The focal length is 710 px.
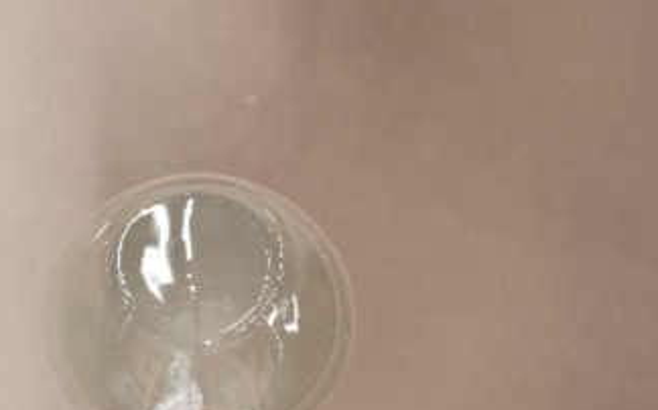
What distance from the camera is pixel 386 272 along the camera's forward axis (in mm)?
230

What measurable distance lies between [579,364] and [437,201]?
0.256ft

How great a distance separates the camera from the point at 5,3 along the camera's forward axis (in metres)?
0.183

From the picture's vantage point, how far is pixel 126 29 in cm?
19.2

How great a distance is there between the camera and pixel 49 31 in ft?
0.616

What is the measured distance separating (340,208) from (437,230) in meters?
0.031

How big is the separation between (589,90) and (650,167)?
32mm

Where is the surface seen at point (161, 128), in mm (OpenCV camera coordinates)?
(-49, -22, 202)

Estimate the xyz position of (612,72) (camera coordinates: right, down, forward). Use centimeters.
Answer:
(7.7, -3.7, 22.3)

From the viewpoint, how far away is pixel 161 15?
0.633 ft

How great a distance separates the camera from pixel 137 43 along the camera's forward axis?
0.194 metres

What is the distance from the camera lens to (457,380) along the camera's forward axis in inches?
9.71

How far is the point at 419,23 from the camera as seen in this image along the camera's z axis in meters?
0.208
